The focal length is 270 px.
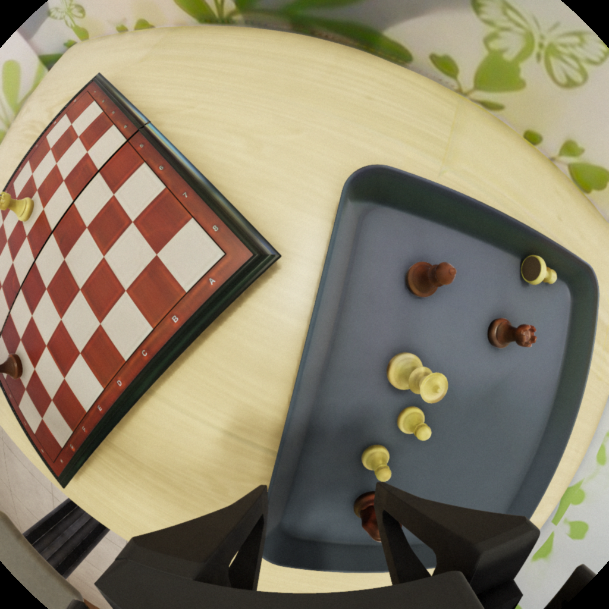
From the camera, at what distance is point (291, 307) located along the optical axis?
190mm

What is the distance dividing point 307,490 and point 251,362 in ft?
0.376

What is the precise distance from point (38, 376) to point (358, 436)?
0.942 ft

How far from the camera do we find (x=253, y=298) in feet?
0.624

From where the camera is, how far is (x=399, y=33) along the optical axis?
15.8cm

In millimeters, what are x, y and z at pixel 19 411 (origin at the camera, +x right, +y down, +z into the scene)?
(-301, 113, 159)

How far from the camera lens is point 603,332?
0.626 feet

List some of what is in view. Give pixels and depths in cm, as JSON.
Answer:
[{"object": "yellow chess pawn", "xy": [380, 456], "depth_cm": 17.3}, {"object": "chessboard", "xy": [82, 332], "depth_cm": 16.1}]

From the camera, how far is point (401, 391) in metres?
0.186

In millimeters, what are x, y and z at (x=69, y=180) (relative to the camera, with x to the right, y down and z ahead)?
(-211, -111, 164)

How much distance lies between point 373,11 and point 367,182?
187 mm

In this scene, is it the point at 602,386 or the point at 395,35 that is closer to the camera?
the point at 395,35

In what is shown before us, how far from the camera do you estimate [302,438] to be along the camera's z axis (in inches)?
7.09

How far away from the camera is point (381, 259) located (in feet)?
0.619

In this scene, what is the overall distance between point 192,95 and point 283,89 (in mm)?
90

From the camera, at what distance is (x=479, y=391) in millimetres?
186
